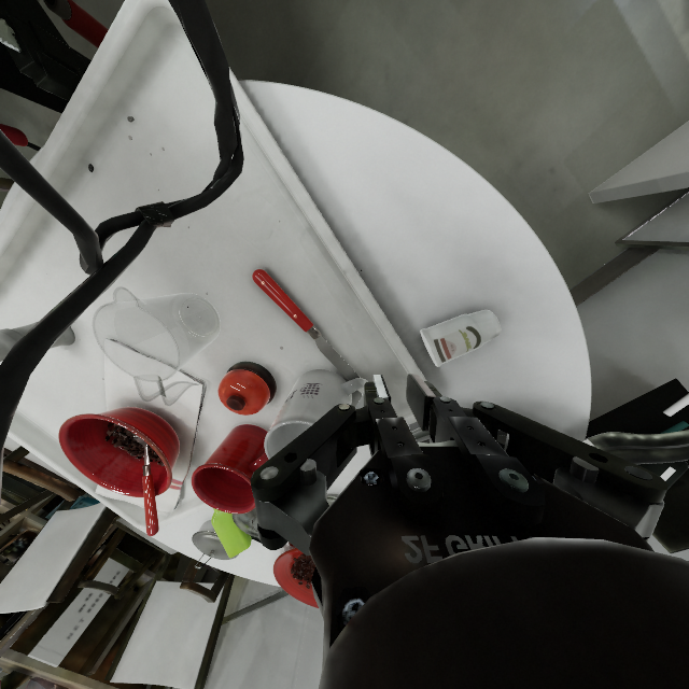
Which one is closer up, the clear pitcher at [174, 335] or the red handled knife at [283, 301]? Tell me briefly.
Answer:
Should be the clear pitcher.
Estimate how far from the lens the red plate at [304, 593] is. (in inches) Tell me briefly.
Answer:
The depth is 21.2 in.
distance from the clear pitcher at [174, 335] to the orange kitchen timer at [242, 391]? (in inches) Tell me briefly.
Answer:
About 4.1 in.
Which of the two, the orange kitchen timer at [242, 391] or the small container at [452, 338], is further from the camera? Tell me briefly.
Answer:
The orange kitchen timer, I'd say.
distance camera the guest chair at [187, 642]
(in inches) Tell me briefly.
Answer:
Estimated at 41.5 in.
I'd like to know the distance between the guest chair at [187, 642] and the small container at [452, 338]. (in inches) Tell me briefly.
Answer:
Somewhere around 69.8 in.
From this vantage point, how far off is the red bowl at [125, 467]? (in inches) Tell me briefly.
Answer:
Looks like 15.2 in.
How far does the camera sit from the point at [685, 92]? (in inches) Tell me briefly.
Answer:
25.8 in from the camera.
